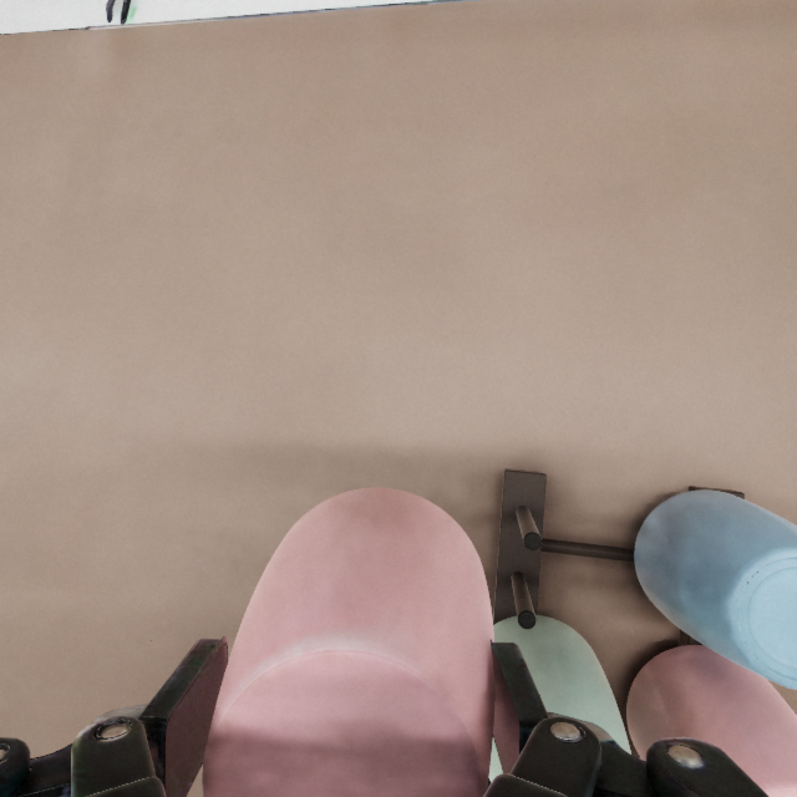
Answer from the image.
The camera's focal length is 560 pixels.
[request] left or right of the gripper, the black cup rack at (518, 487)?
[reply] Right
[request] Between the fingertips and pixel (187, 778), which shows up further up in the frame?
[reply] The fingertips
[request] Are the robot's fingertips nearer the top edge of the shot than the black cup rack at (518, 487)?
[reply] No
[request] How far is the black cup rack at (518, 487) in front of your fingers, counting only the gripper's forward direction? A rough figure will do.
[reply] Roughly 7 inches
